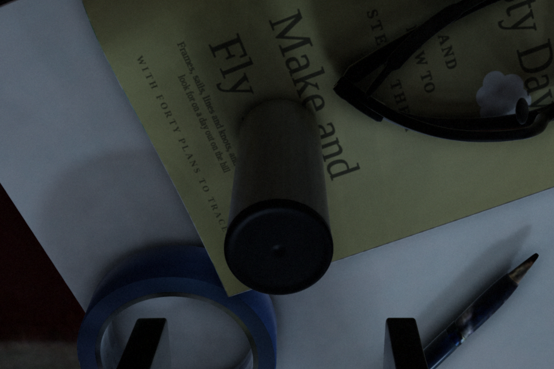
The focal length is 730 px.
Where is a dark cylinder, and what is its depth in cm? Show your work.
Location: (270, 238)
Endpoints: (231, 197), (327, 197)
Apparent span = 327 - 231 = 96 px
Physical span ≈ 2.9 cm
Distance = focal length * physical span / apparent span = 730 * 2.9 / 96 = 22.1 cm
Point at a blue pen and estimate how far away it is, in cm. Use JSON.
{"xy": [489, 303], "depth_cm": 34.9}
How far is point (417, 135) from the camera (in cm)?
27.9
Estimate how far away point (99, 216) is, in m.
0.336
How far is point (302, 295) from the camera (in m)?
0.358
